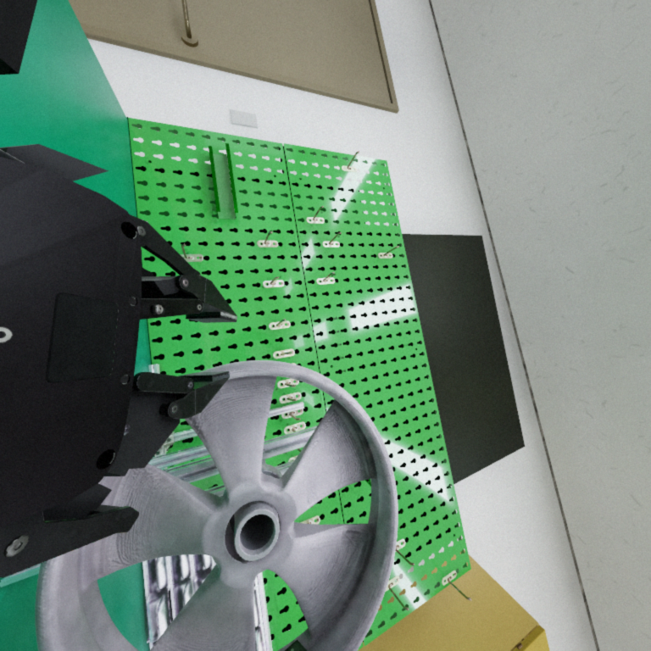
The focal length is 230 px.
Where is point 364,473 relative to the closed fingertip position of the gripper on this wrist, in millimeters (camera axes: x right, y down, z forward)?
(129, 154, 85)

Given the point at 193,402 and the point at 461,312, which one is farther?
the point at 461,312

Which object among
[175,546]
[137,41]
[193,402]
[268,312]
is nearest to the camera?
[193,402]

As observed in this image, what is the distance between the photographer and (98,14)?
3.025 ft

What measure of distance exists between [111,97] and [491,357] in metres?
1.805

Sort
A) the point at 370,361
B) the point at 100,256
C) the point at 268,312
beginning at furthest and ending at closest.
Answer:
the point at 370,361 > the point at 268,312 > the point at 100,256

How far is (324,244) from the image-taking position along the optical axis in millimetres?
892

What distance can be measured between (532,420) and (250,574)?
75.10 inches

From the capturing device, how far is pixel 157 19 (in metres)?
0.999

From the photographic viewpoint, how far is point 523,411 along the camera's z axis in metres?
1.422

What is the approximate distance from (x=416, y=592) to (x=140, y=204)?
162.0cm

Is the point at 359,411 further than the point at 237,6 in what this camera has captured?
No

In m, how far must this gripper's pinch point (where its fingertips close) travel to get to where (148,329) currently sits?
0.648

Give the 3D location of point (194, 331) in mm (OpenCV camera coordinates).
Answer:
(-405, 20, 696)

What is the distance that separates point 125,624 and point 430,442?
94.9cm

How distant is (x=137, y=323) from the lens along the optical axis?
0.067 meters

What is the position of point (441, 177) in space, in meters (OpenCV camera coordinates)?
(0.762, -0.974, 1.483)

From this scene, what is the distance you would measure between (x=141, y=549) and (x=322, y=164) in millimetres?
1163

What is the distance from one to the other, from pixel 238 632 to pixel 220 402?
0.654 ft

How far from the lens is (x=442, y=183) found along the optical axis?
148.0 cm

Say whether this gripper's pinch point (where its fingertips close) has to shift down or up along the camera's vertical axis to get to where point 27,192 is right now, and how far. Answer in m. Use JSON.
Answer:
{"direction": "up", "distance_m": 0.043}

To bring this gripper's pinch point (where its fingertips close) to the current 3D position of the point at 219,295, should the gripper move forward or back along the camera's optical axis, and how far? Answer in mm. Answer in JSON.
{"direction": "back", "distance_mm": 31}

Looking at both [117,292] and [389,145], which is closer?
[117,292]

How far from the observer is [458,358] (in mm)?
1150

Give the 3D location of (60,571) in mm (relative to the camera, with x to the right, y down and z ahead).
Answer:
(-191, 177, 162)

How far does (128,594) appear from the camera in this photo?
1.359 feet

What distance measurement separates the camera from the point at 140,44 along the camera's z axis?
37.40 inches
